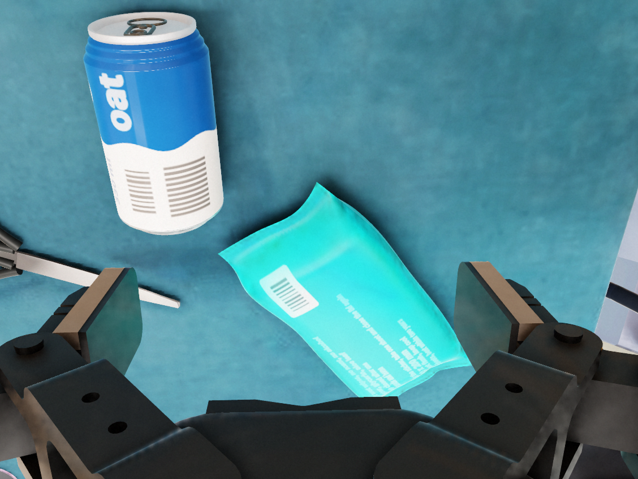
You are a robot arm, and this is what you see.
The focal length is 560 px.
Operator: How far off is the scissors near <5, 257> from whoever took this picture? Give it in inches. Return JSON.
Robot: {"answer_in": 15.5}
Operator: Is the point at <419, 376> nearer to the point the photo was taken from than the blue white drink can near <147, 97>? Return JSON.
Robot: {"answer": false}
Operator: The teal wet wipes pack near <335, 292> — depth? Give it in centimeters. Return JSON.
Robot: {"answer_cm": 38.7}
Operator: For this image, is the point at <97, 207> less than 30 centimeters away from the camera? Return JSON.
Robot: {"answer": false}
